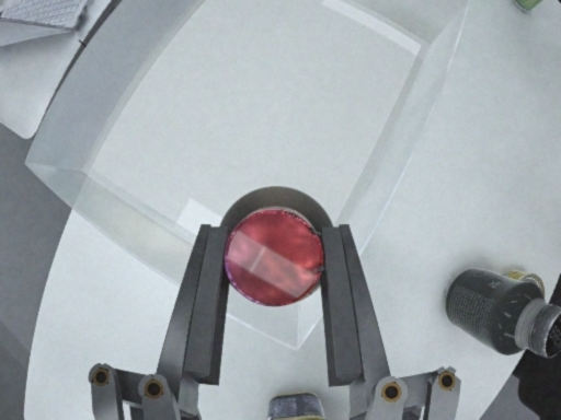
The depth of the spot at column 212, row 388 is 9.9 inches.
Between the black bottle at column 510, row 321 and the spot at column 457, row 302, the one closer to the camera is the black bottle at column 510, row 321.
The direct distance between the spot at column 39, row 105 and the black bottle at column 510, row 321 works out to 27.4 inches.
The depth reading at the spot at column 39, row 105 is 14.4 inches.
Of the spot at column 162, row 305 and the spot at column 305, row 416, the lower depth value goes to the spot at column 305, row 416.
